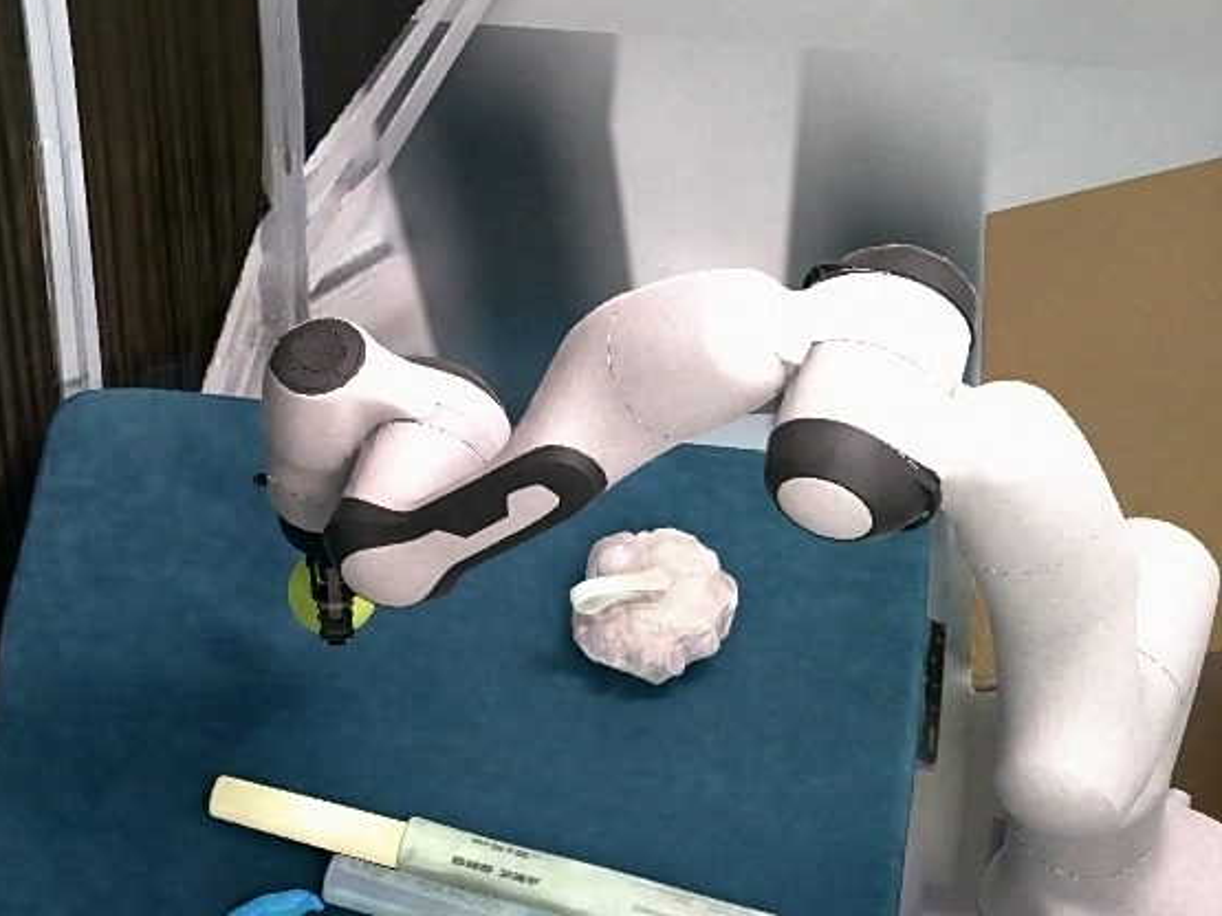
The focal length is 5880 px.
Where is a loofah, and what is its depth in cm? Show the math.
Position in the image: (646, 602)
Opposite edges: (585, 577), (728, 630)
Size in the image = √((728 - 585)² + (630 - 577)²) = 153 px
Physical size ≈ 11.8 cm
Distance = focal length · physical size / size in the image = 5880 · 11.8 / 153 = 453.5 cm
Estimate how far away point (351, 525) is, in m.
4.17
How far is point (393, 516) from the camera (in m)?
4.16
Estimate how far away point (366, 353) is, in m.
4.21
